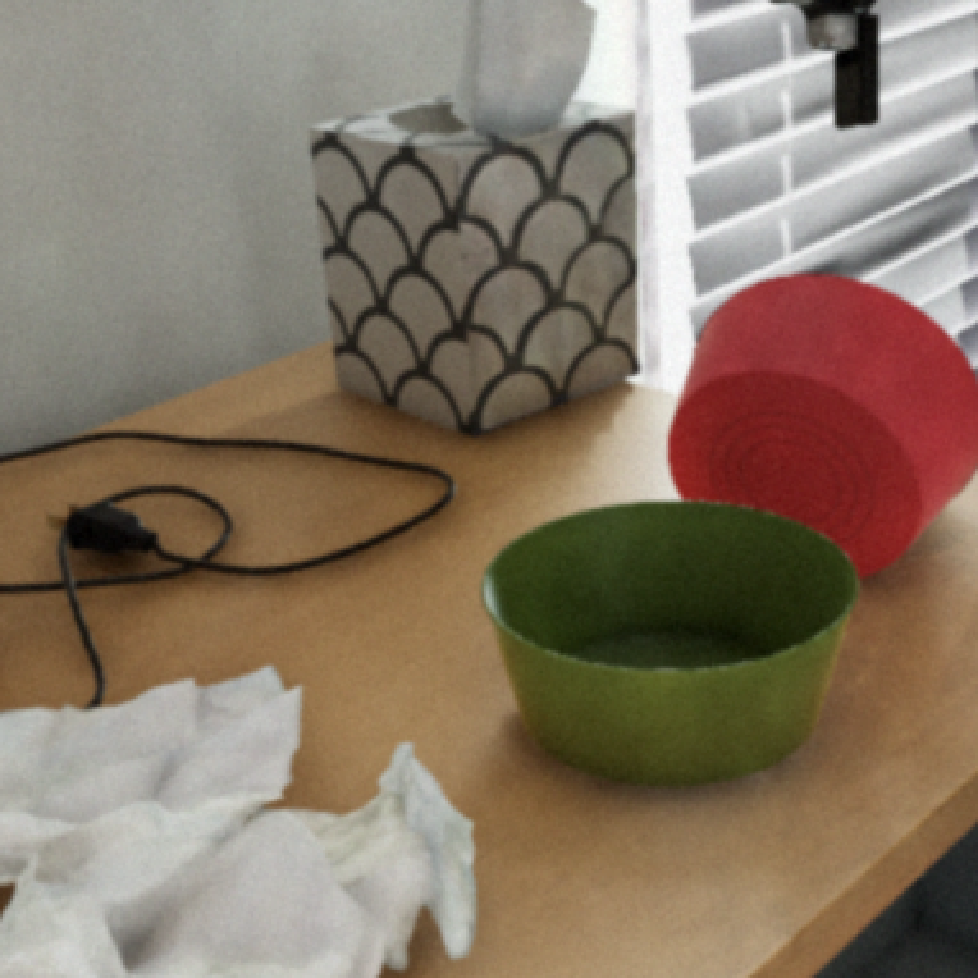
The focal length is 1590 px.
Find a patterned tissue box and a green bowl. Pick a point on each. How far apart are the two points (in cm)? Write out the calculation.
Patterned tissue box: pixel (416, 208), depth ~ 72.0 cm
Green bowl: pixel (638, 687), depth ~ 46.6 cm
Gap across the image ~ 22.3 cm
Depth gap = 72.0 - 46.6 = 25.4 cm
Total distance = sqrt(gap across the image**2 + depth gap**2) = sqrt(22.3**2 + 25.4**2) = 33.8 cm
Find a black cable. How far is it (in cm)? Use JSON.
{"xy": [111, 533], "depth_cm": 65.0}
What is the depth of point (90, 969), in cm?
37.6
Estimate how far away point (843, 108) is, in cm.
58.7
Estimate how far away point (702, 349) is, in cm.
59.9
